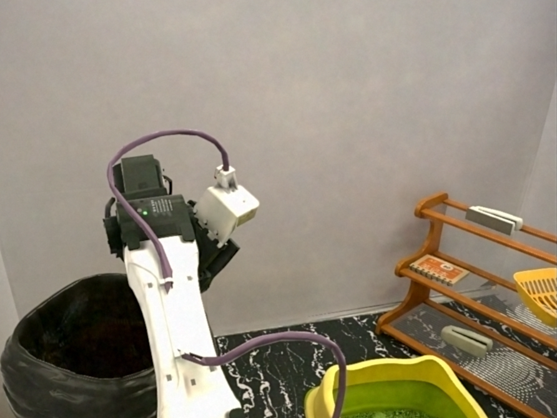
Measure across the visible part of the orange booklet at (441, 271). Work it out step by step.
Actual size ≈ 10.6 cm
Edges: (415, 261), (462, 280)
Apparent size = √((462 - 415)² + (280 - 261)²) = 51 px
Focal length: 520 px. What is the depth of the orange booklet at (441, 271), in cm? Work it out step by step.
Depth = focal length · actual size / apparent size = 520 · 10.6 / 51 = 108.1 cm
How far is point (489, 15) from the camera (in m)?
1.040
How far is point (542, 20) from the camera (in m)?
1.079
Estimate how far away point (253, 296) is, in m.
1.215
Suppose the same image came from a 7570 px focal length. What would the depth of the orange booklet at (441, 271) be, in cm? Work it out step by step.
Depth = focal length · actual size / apparent size = 7570 · 10.6 / 51 = 1573.4 cm
